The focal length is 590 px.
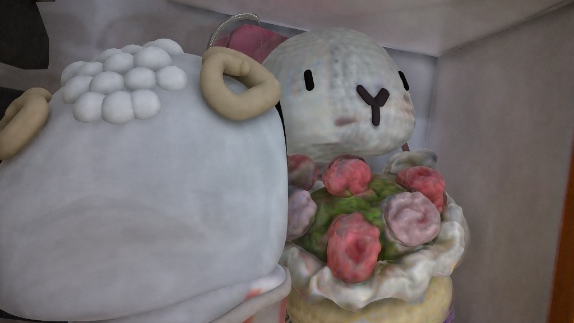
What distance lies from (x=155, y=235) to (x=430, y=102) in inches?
6.85

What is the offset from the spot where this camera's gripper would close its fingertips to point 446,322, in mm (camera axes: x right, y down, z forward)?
(128, 43, 11)

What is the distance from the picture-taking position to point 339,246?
0.541ft

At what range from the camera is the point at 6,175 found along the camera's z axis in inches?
5.46

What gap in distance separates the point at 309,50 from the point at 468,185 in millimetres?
83

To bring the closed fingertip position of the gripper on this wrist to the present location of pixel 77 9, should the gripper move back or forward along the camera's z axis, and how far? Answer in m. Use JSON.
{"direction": "forward", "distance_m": 0.051}

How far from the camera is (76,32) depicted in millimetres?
244

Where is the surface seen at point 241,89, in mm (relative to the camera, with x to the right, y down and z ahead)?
(-12, -19, 155)

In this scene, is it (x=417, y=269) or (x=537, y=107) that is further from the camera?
(x=537, y=107)

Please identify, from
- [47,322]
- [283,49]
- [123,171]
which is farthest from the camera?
[283,49]

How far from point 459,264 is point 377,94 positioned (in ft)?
0.234

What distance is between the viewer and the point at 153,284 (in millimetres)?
144

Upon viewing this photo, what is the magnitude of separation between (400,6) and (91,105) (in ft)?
0.404

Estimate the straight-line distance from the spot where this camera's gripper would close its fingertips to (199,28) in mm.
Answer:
101

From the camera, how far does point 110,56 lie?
0.149 metres

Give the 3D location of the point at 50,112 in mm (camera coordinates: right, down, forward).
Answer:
(-58, -12, 146)

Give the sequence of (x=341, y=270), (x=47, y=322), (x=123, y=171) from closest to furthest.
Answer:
(x=123, y=171), (x=341, y=270), (x=47, y=322)

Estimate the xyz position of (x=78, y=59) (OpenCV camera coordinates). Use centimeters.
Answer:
(-8.6, -4.2, 24.4)

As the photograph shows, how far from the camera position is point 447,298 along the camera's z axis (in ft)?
0.619

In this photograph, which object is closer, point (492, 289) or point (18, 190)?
point (18, 190)

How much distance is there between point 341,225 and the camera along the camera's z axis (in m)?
0.168

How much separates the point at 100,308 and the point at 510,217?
134mm

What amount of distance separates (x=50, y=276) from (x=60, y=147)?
30 mm

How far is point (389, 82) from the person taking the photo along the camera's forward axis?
20.3 centimetres

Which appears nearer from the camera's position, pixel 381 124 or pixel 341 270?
pixel 341 270

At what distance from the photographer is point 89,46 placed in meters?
0.245

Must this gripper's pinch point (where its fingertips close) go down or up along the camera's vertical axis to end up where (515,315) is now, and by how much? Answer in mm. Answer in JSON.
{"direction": "down", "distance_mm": 36}
